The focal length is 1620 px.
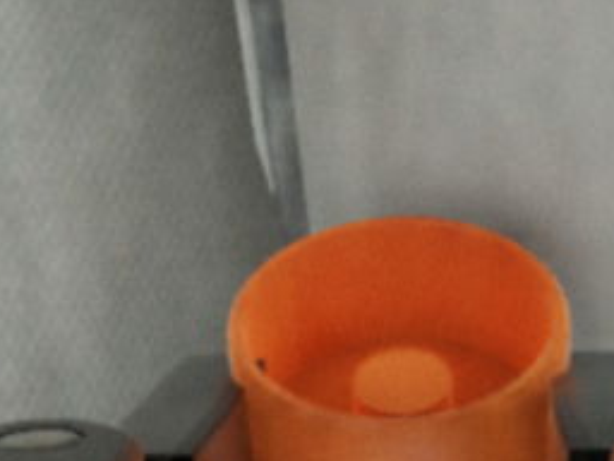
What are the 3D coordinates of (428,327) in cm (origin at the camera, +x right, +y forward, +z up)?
(1.1, 14.1, -0.8)

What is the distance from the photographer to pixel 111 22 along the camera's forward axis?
197mm

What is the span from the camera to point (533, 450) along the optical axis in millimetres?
121

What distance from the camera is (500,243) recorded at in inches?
5.19

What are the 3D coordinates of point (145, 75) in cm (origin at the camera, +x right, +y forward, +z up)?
(-2.0, 20.1, 1.9)

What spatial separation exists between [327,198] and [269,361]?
0.114 feet

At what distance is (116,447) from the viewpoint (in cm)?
9.0

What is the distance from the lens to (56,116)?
193mm

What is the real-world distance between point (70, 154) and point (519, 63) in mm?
68

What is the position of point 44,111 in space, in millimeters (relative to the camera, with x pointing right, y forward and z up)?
(-31, 192, 14)

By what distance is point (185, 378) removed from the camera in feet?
0.414

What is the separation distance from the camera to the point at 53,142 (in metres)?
0.194

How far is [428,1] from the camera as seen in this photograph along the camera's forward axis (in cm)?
14.8

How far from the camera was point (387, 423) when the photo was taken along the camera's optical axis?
115mm

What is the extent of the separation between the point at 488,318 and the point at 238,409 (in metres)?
0.028
